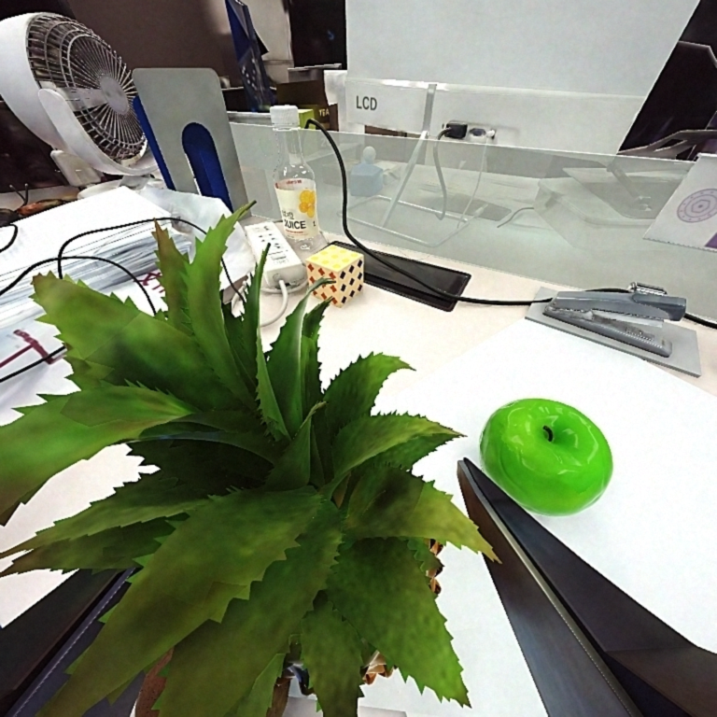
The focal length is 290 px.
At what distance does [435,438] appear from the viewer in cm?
8.6

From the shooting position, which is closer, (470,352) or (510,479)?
(510,479)

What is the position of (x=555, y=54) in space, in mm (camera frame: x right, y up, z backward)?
(274, 422, -397)

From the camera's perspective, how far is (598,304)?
33.7 centimetres

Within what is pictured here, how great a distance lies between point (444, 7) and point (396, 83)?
0.117 meters

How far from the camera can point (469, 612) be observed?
18.0 cm

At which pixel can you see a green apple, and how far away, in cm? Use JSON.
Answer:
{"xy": [564, 441], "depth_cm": 18.9}

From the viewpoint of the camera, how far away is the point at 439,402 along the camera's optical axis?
28.9 cm

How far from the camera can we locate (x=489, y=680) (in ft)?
0.525

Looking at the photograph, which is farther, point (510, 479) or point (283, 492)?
point (510, 479)

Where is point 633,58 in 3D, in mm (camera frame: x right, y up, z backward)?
(345, 376, -358)

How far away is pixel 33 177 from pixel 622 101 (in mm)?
1311

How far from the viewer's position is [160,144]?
45.0 centimetres

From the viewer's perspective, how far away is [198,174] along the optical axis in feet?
1.975

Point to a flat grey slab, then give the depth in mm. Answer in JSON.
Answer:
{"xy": [688, 360], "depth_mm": 321}

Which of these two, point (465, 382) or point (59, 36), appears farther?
point (59, 36)

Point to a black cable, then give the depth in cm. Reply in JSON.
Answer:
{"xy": [370, 252], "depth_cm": 41.2}

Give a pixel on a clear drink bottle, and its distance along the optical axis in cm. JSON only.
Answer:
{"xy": [294, 206], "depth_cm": 45.8}

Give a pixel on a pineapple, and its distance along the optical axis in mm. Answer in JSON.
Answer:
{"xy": [329, 536], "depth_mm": 57}

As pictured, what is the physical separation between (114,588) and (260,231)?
52.4 cm

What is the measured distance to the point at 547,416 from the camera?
19.7 cm

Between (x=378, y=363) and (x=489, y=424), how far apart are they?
166mm
